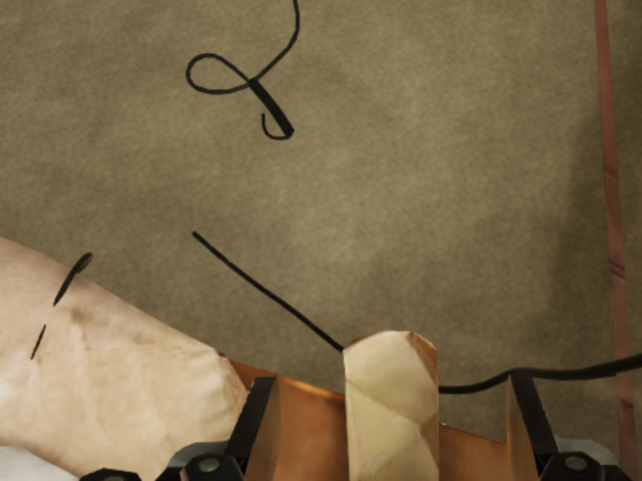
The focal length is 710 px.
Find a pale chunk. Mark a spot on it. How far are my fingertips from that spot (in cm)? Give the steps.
Where the fingertips would meet: at (394, 397), depth: about 20.0 cm
Pale chunk: at (377, 448), depth: about 25.0 cm
Ahead = object depth - fingertip depth = 25.0 - 20.0 = 5.0 cm
Right of the fingertips: about -0.6 cm
Down from the fingertips: about 2.9 cm
Total distance = sqrt(ahead^2 + right^2 + down^2) = sqrt(5.0^2 + (-0.6)^2 + 2.9^2) = 5.8 cm
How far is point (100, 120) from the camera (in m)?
1.253
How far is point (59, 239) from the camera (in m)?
1.160
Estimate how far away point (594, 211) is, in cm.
117.9
